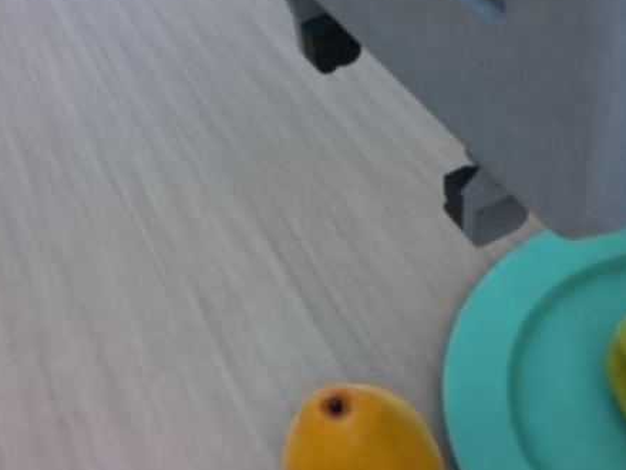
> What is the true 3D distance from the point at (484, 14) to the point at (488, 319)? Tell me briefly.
0.296 m
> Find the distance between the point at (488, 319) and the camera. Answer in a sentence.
I'd estimate 0.424 m.
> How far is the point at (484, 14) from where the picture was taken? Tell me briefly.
Roughly 0.147 m from the viewpoint.
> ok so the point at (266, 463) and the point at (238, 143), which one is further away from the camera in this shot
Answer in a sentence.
It would be the point at (238, 143).
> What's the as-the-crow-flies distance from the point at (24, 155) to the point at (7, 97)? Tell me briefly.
Somewhere around 0.079 m.
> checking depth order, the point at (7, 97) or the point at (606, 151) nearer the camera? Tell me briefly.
The point at (606, 151).
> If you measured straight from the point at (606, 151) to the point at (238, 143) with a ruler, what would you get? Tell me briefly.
Just about 0.439 m.
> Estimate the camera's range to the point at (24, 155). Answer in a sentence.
That's 0.576 m.
